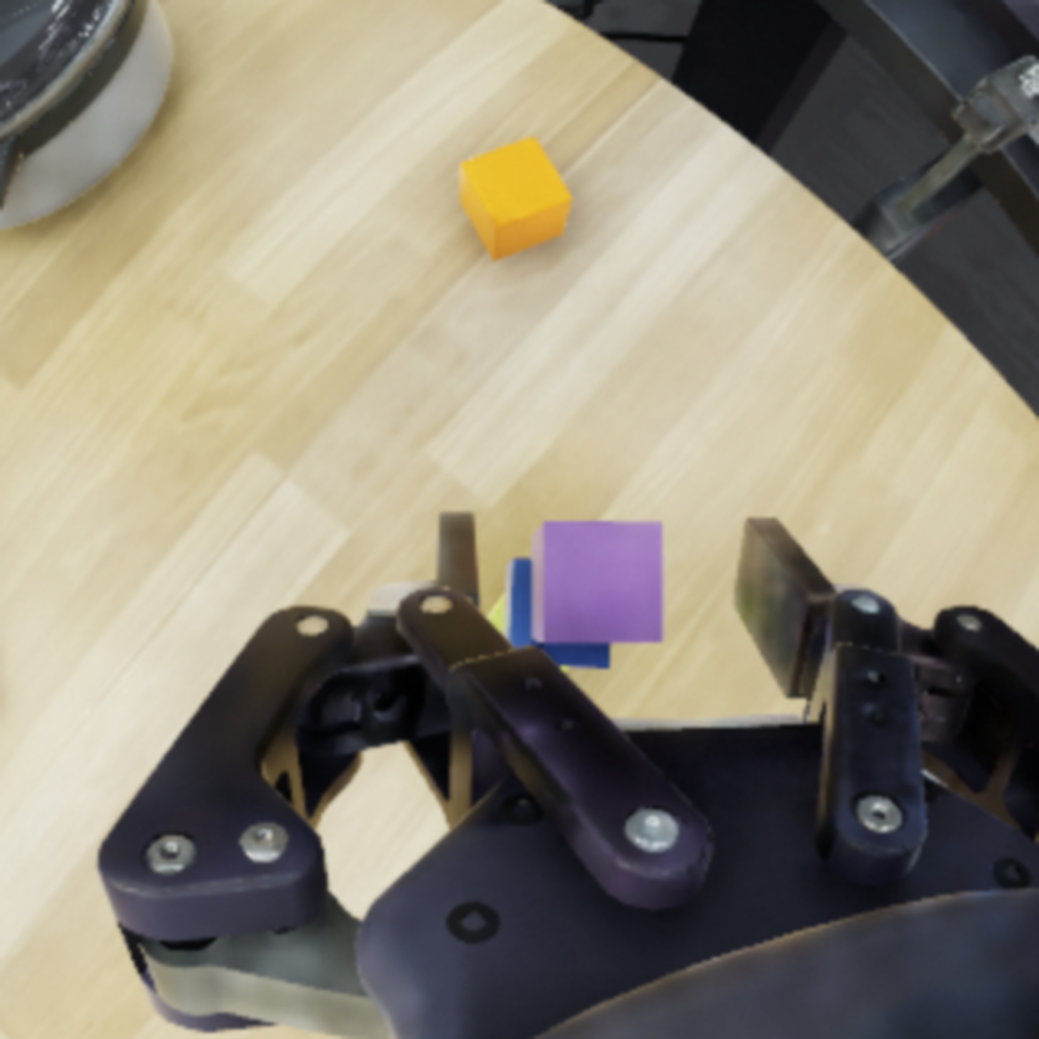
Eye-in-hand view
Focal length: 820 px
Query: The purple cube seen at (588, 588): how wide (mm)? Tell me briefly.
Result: Probably around 28 millimetres.
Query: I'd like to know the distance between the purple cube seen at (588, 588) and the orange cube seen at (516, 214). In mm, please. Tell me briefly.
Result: Roughly 122 millimetres.
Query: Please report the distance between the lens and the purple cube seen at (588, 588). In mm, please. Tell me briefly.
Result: Close to 167 millimetres.
